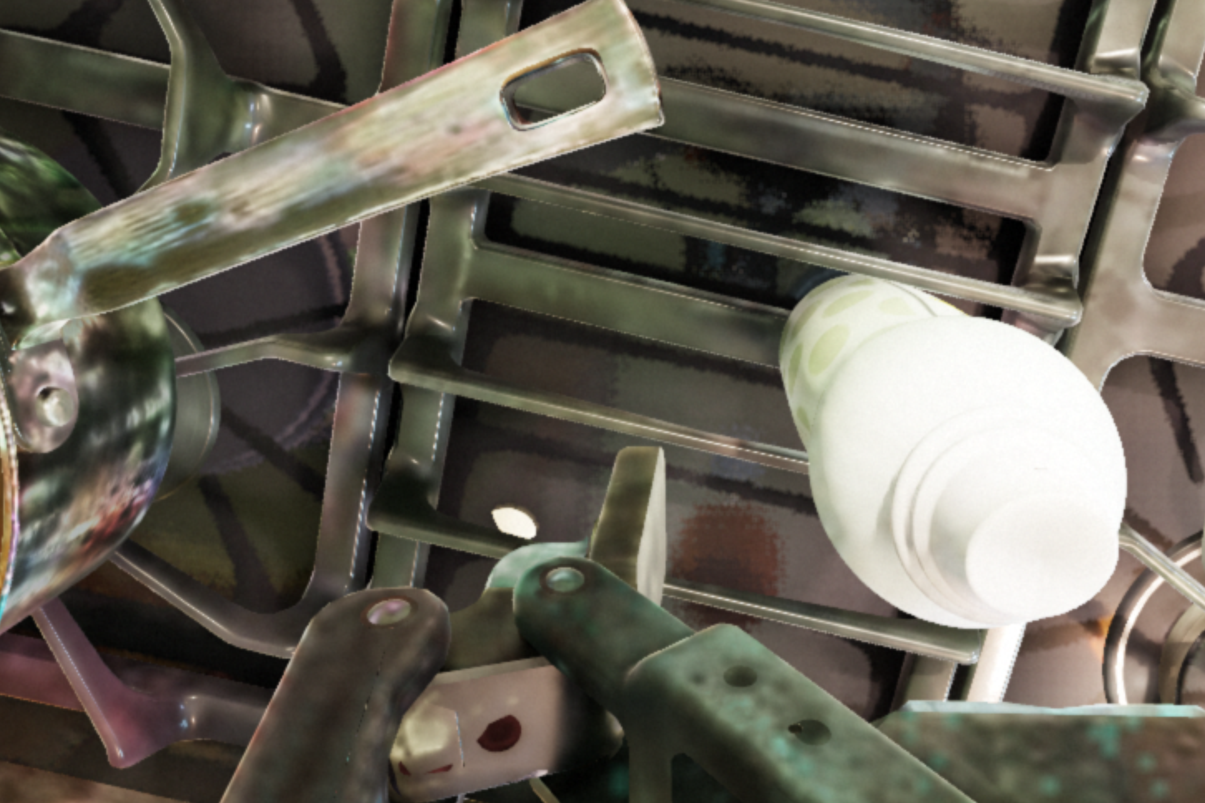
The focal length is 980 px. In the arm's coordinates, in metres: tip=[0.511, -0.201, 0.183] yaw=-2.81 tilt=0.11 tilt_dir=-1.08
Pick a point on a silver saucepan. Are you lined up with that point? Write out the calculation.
Silver saucepan: at (37, 510)
Going straight down, the gripper lands at: (846, 313)
Gap right in the image ~ -0.203 m
Gap up in the image ~ -0.032 m
Image right, in the arm's axes = (cos(yaw), sin(yaw)) = (cos(-2.81), sin(-2.81)) = (-0.946, -0.326)
Image up, in the arm's axes = (-sin(yaw), cos(yaw)) = (0.326, -0.946)
Move = gap right * image right + gap up * image up = -0.203 * (-0.946, -0.326) + (-0.032) * (0.326, -0.946) = (0.182, 0.096) m
Target = tip + move = (0.511, -0.201) + (0.182, 0.096) = (0.693, -0.105) m
Length of the move = sqrt(0.182**2 + 0.096**2) = 0.206 m
Lined up (within 0.02 m)? 0.206 >= 0.02, so no
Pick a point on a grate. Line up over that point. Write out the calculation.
Grate: at (195, 133)
Going straight down, the gripper lands at: (846, 313)
Gap right in the image ~ -0.199 m
Gap up in the image ~ 0.059 m
Image right, in the arm's axes = (cos(yaw), sin(yaw)) = (cos(-2.81), sin(-2.81)) = (-0.946, -0.326)
Image up, in the arm's axes = (-sin(yaw), cos(yaw)) = (0.326, -0.946)
Move = gap right * image right + gap up * image up = -0.199 * (-0.946, -0.326) + 0.059 * (0.326, -0.946) = (0.207, 0.009) m
Target = tip + move = (0.511, -0.201) + (0.207, 0.009) = (0.718, -0.192) m
Length of the move = sqrt(0.207**2 + 0.009**2) = 0.207 m
Lined up before the move (within 0.02 m)? 0.207 >= 0.02, so no
